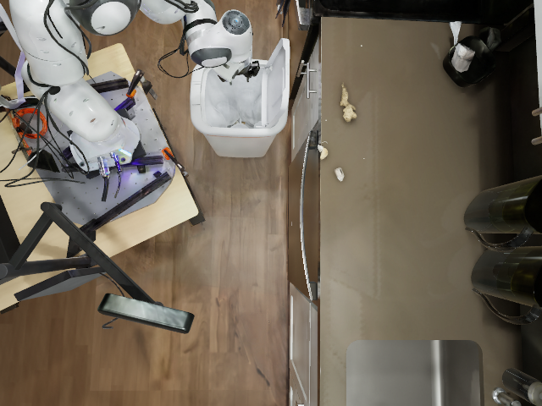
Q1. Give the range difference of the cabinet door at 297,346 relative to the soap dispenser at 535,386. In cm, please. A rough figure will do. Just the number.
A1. 62

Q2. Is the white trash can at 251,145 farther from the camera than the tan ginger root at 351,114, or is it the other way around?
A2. white trash can

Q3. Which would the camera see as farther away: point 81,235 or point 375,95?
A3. point 375,95

